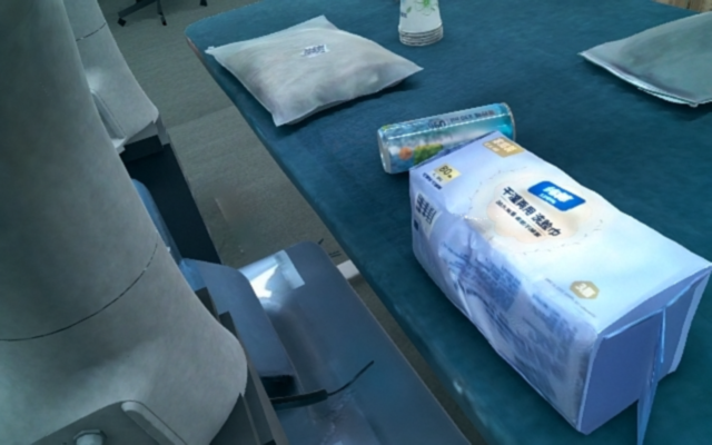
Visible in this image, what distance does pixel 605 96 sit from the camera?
26.37 inches

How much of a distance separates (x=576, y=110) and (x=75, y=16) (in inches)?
24.70

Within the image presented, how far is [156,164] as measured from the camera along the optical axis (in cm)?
75.4

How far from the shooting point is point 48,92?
0.208 meters

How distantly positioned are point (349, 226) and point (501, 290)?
8.94 inches

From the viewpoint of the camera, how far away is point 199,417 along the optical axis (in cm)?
34.7

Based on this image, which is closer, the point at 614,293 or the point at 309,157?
the point at 614,293

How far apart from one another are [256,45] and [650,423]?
77.5cm

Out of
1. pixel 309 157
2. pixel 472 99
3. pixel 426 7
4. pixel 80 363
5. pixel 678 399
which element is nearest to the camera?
pixel 80 363

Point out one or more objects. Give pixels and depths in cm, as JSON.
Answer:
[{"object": "frosted plastic bag", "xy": [656, 63], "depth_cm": 67.1}]

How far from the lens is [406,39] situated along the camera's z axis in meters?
0.880

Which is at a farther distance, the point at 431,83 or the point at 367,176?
the point at 431,83

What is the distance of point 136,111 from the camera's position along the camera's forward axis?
0.727 meters

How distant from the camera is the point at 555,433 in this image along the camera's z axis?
0.352 metres

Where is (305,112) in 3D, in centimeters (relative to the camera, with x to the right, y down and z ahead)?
(-6.9, -14.9, 71.1)

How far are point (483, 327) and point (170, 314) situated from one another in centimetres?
21.6

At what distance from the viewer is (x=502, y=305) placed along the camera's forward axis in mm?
343

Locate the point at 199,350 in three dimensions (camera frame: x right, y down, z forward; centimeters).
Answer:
(-10.5, 8.6, 34.9)
